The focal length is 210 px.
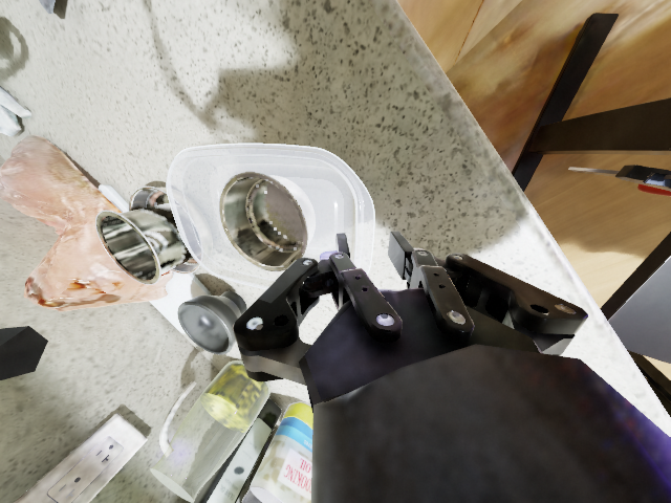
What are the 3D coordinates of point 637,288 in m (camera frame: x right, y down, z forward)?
(0.359, 0.044, 0.253)

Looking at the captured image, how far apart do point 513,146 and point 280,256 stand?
1.031 meters

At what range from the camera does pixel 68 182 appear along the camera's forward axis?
0.325 meters

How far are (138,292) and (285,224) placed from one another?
29.5 centimetres

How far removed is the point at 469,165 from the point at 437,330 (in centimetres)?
17.1

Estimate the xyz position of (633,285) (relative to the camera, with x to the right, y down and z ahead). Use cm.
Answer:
(36.0, 4.1, 25.8)

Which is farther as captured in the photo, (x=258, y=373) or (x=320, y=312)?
(x=320, y=312)

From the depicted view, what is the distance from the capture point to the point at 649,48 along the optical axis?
642 millimetres

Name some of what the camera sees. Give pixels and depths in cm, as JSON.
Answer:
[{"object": "steel bowl", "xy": [280, 224], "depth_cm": 27.1}, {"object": "tall steel cup", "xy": [148, 255], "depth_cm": 32.2}, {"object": "glass jug", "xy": [234, 411], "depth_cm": 36.9}, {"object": "small bowl", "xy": [199, 324], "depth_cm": 35.0}]

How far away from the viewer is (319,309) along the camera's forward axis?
0.315 m

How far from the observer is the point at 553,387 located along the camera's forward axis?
0.036 meters

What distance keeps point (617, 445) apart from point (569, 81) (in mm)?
1066

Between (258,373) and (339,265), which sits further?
(339,265)

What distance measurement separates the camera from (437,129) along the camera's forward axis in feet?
0.602

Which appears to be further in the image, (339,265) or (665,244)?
(665,244)

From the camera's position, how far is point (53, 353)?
347mm

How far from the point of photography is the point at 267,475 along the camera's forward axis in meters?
0.329

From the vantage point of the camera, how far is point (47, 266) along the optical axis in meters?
0.283
